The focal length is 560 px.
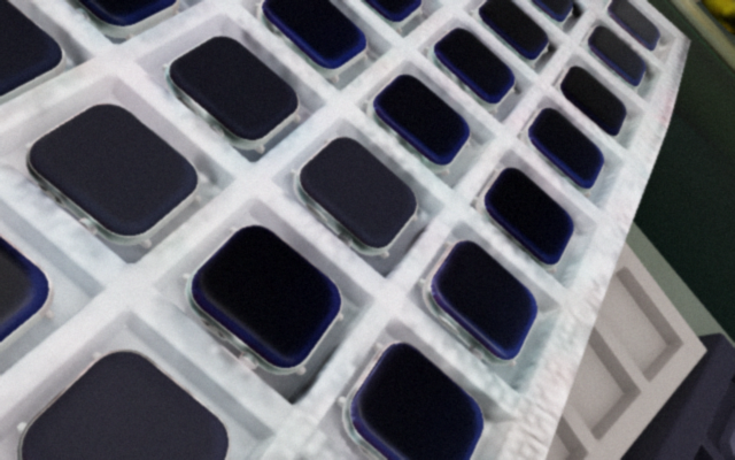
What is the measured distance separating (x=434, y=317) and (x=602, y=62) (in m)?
0.221

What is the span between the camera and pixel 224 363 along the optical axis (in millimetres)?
159

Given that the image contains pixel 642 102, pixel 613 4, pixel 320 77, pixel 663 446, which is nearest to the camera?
pixel 320 77

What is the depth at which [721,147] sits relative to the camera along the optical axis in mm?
527

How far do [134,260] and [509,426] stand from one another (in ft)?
0.440

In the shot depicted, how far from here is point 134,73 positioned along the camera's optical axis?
7.53 inches

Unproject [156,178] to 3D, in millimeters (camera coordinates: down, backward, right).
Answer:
(-16, -176, -66)

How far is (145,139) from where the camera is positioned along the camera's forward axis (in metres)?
0.181

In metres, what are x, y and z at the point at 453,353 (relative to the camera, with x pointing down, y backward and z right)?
(0.043, -0.193, 0.030)

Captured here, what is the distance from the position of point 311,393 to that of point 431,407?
0.132ft

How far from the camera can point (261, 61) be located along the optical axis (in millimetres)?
218

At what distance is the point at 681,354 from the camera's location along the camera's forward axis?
320 mm

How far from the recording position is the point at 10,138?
16.7cm

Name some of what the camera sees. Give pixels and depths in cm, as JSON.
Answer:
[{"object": "watch", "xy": [396, 393], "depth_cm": 17.6}]

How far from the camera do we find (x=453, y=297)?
0.203m

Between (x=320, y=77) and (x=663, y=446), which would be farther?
(x=663, y=446)

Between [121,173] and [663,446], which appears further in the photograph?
[663,446]
